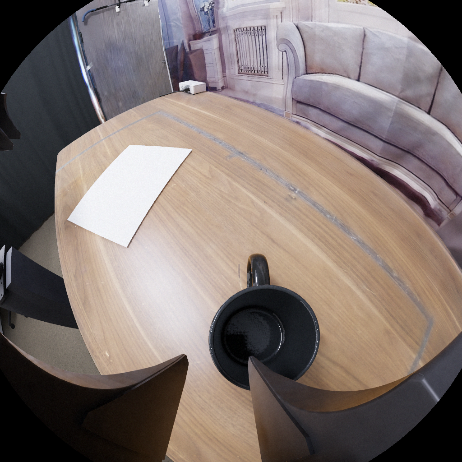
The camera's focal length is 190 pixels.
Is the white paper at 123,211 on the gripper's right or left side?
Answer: Left
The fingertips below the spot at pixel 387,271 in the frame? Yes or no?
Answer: Yes
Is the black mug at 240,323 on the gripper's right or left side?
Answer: Right
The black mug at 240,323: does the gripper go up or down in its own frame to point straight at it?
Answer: Down
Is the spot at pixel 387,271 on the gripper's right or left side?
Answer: Right
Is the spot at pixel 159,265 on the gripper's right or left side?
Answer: Left
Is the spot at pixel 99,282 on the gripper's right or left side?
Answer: Left
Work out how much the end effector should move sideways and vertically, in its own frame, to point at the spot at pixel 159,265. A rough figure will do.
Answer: 0.10 m left, 0.02 m down
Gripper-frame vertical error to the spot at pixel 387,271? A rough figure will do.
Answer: 0.04 m down
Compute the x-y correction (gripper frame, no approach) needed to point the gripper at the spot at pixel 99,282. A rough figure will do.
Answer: 0.21 m left, 0.05 m down
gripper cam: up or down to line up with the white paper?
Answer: Up
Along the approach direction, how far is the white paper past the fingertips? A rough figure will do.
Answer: Around 0.25 m
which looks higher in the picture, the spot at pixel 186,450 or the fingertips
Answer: The fingertips
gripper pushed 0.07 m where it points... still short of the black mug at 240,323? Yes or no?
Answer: Yes
